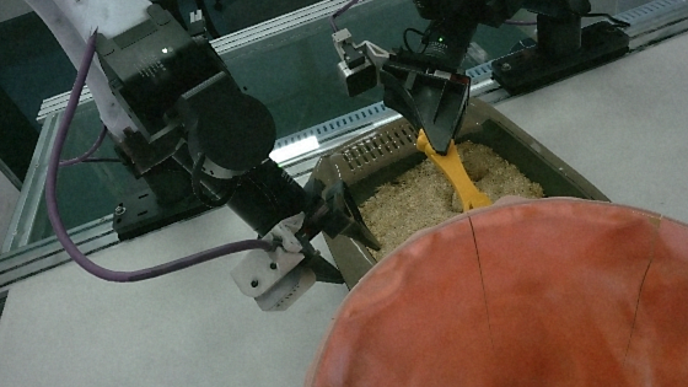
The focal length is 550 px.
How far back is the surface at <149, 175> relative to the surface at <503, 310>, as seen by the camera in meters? 0.389 m, approximately.
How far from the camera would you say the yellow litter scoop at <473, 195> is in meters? I'd estimate 0.536 m.
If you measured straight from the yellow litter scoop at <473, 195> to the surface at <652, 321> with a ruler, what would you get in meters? They're about 0.237 m apart.
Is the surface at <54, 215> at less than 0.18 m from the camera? no
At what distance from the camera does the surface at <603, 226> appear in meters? Somewhere near 0.306 m.
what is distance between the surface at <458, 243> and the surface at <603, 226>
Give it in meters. Roughly 0.083 m in a straight line.
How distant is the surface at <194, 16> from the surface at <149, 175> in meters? It's about 0.803 m.
